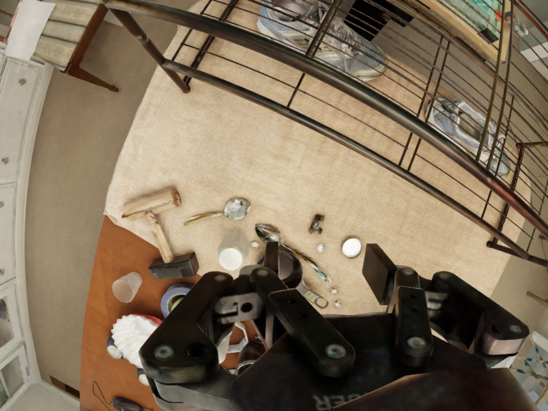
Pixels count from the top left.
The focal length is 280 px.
Euclidean the wooden chair seen at (71,45)–the black block seen at (188,269) (mm) ... 985
the black block seen at (188,269) depth (from camera) (mm) ... 511
the clear small cup seen at (119,288) distance from viewpoint (mm) ... 516
the wooden chair seen at (71,45) vs the black shoe rack seen at (352,85) nearer camera ... black shoe rack
direct distance the clear small cup seen at (119,288)–the long utensil seen at (231,209) (mm) ... 299
closer one (pixel (50,276), the long utensil seen at (231,209)) ... long utensil seen at (231,209)
